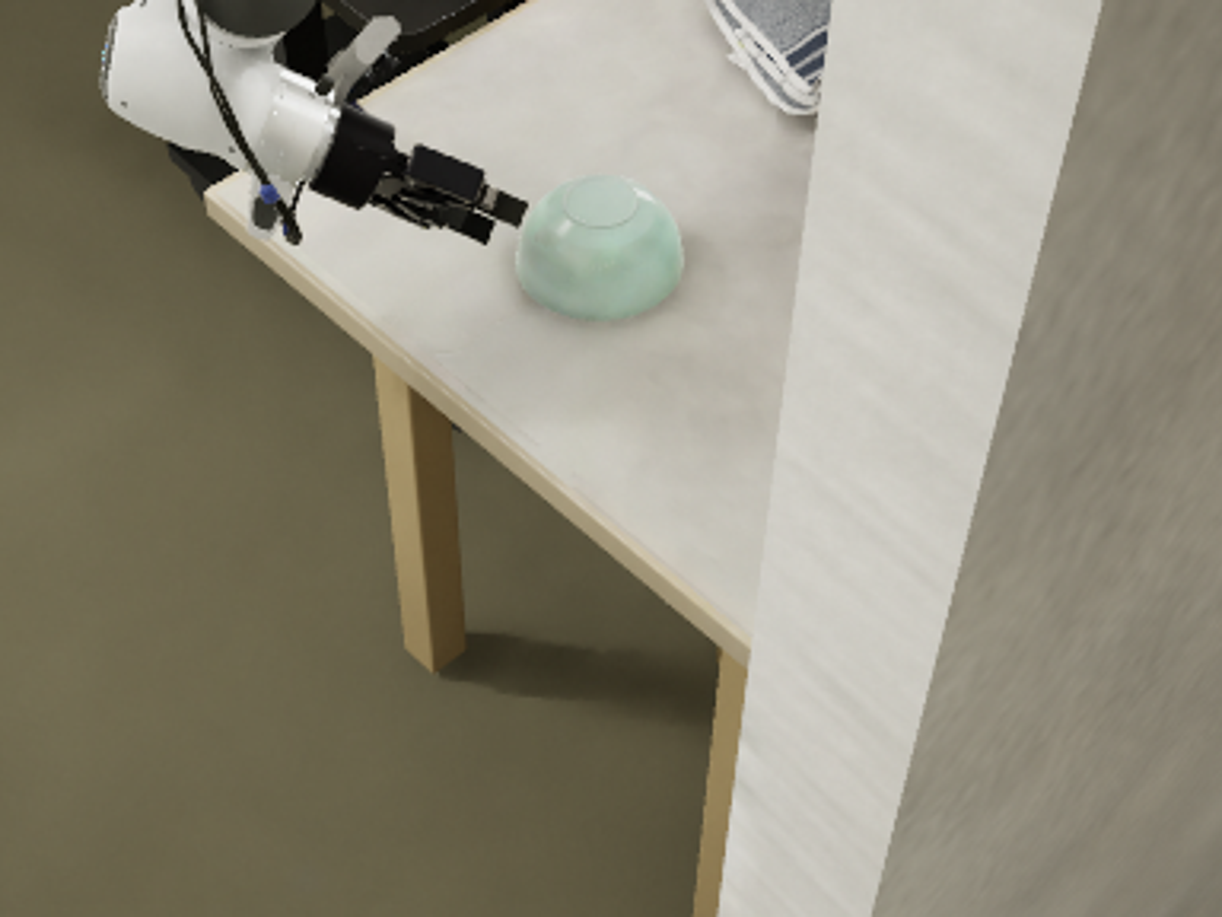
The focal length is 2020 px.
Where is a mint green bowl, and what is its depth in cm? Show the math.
Position in the image: (580, 256)
Edge pixels: (519, 248), (680, 248)
Size in pixels = 680 - 519 = 161 px
Physical size: about 14.1 cm
Distance from the camera = focal length * physical size / size in pixels = 2020 * 14.1 / 161 = 176.9 cm
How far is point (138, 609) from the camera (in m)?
2.501
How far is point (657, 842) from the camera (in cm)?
229.2
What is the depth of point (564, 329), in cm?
176.2
